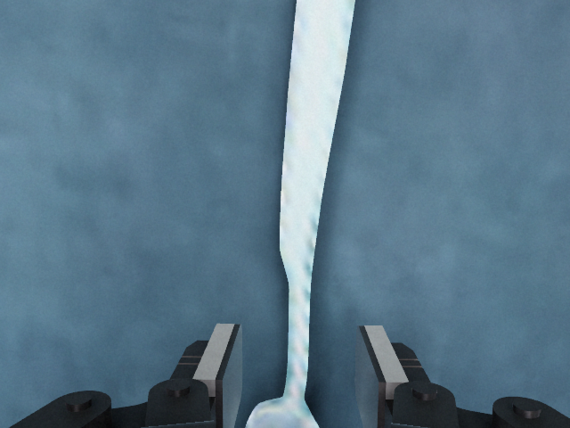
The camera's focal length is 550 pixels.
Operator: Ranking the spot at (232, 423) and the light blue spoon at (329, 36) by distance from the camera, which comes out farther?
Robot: the light blue spoon at (329, 36)
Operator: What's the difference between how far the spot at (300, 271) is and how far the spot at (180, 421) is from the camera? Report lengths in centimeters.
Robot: approximately 7.5 centimetres
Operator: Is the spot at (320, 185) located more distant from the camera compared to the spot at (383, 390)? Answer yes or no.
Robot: yes
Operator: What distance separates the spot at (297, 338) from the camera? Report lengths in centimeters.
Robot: approximately 17.7 centimetres
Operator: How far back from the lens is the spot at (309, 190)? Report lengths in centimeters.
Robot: approximately 17.3 centimetres
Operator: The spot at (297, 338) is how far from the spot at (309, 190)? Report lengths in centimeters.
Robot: approximately 4.8 centimetres
